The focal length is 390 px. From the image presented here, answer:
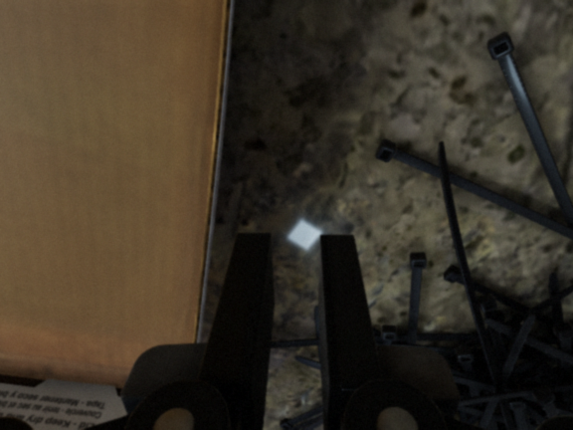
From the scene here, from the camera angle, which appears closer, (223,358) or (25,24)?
(223,358)

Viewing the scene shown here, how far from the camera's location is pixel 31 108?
15.4 cm

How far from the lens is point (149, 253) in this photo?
0.184 m

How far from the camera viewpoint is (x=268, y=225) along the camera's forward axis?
17.6 centimetres

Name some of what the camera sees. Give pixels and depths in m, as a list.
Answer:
- black zip ties (504, 376): 0.189 m

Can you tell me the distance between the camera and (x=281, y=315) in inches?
7.96

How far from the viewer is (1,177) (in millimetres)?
169

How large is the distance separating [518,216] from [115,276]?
0.190 metres

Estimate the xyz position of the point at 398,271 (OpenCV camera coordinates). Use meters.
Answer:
(0.055, 0.027, 0.186)

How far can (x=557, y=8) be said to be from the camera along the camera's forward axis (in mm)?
129

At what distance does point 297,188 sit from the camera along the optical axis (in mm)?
167

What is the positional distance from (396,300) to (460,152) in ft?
0.264

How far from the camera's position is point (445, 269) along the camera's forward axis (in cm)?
18.4

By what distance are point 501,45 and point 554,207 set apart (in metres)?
0.080

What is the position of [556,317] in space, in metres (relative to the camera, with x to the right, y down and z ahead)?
(0.137, 0.052, 0.190)

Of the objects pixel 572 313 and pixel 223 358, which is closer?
pixel 223 358

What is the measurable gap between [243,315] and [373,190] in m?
0.115

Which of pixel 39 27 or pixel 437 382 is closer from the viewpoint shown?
pixel 437 382
